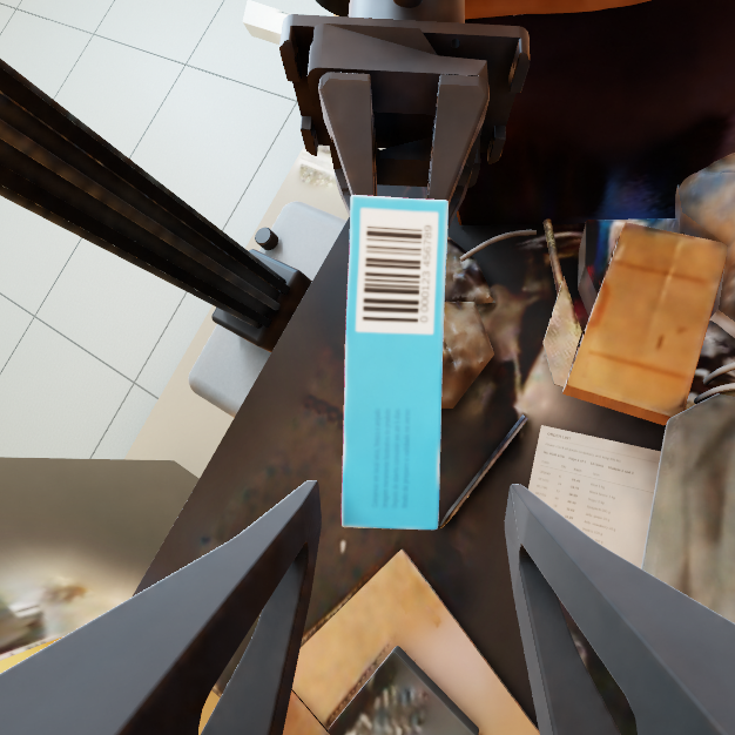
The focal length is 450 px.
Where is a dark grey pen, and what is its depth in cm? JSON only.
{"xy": [458, 505], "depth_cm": 49.2}
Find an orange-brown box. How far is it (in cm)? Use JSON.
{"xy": [646, 342], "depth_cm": 39.6}
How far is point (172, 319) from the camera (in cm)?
123.4
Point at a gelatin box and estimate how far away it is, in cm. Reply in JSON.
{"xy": [406, 305], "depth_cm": 11.9}
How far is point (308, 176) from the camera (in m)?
1.215
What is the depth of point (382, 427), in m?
0.120
